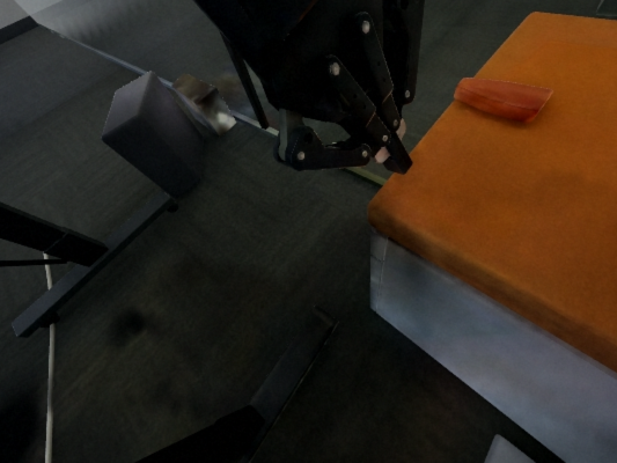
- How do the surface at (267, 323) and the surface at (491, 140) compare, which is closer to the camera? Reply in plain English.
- Comparing the surface at (267, 323) with the surface at (491, 140), the nearer to the camera is the surface at (491, 140).
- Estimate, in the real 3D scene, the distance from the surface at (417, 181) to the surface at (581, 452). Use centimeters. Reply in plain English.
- The distance from the surface at (417, 181) to the surface at (581, 452) is 47.5 centimetres.
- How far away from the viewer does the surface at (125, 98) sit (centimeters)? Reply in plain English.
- The surface at (125, 98) has a depth from the camera of 88.4 centimetres.
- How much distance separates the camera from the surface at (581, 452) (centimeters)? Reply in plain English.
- The camera sees the surface at (581, 452) at a depth of 28.8 centimetres.
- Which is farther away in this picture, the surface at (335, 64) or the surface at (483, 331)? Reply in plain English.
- Of the surface at (335, 64) and the surface at (483, 331), the one sitting further away is the surface at (483, 331).
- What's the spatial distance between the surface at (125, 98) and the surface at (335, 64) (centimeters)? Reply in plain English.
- The straight-line distance between the surface at (125, 98) and the surface at (335, 64) is 108.5 centimetres.
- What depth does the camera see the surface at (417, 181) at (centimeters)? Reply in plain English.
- In this image, the depth of the surface at (417, 181) is roughly 20.3 centimetres.
